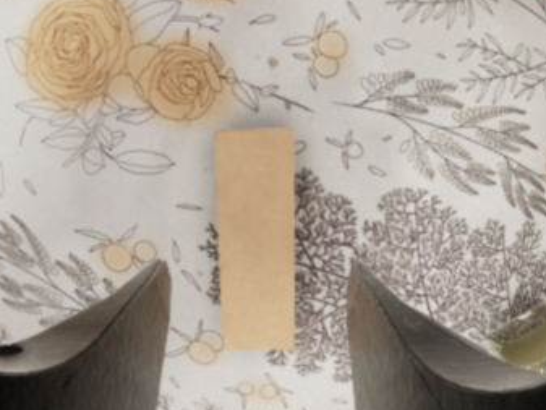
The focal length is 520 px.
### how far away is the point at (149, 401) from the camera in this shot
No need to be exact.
12 cm

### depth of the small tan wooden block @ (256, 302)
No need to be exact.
17 cm

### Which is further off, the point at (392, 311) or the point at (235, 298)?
The point at (235, 298)

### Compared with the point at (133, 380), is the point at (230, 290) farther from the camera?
Yes

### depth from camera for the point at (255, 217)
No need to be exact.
17 cm

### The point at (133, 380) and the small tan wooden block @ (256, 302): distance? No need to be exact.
7 cm

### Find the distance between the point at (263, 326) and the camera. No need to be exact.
18 cm

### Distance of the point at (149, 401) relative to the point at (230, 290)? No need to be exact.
6 cm

